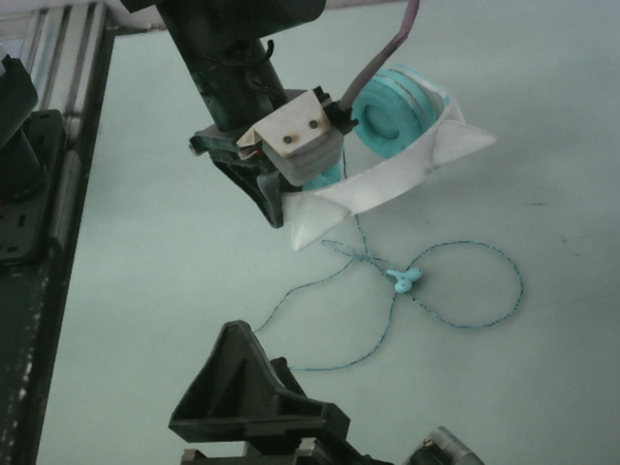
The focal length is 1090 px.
Query: Checking: how far is the spot at column 275, row 290 from my camera right now?
Result: about 973 mm
Query: Please identify which of the spot at column 345, row 97 and the teal wired earphones @ column 405, row 287 is nearest the camera.
Result: the spot at column 345, row 97
Query: Give me the range from the camera to the spot at column 458, row 252.
Result: about 970 mm
Query: i need the depth for the spot at column 435, row 0
Result: about 1206 mm
Query: How long would a straight line from the teal wired earphones @ column 405, row 287 to the spot at column 192, row 237 be?
Result: about 219 mm
